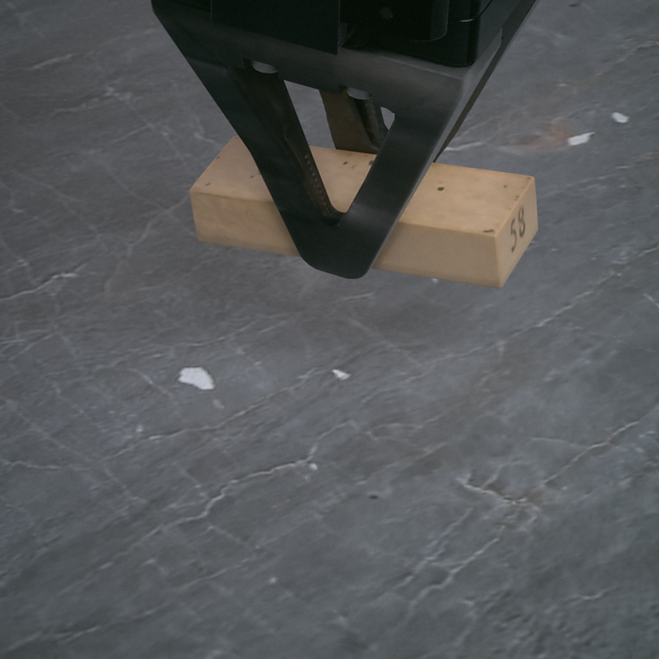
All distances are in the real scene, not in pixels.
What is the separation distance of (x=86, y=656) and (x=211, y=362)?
9.8cm

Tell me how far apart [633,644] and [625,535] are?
32 millimetres

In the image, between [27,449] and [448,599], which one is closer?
[448,599]

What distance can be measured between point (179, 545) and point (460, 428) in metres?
0.070

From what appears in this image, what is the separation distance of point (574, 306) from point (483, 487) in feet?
0.220

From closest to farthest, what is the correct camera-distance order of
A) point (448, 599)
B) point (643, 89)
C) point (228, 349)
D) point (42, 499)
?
point (448, 599) < point (42, 499) < point (228, 349) < point (643, 89)

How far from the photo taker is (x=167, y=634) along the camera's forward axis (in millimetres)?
497

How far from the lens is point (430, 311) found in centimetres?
57.5

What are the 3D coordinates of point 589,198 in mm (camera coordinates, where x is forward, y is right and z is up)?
(605, 66, 33)

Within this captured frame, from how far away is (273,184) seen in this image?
51.6 cm

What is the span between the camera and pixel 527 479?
0.524m

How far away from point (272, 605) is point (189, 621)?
18 millimetres

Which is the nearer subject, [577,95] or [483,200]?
[483,200]

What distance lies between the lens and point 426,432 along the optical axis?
0.540 meters

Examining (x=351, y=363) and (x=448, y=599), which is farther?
(x=351, y=363)

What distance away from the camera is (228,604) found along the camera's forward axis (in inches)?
19.78

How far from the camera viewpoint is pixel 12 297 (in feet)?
1.960

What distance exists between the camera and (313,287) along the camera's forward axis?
1.928ft

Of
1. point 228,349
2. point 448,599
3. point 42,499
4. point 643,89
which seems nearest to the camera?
point 448,599

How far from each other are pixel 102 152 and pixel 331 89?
0.180 meters

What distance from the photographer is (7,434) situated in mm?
555

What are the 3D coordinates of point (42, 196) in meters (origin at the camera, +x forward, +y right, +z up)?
(0.632, -0.076, 0.035)

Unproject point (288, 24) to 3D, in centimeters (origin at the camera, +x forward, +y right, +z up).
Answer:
(44.9, -0.8, 5.8)
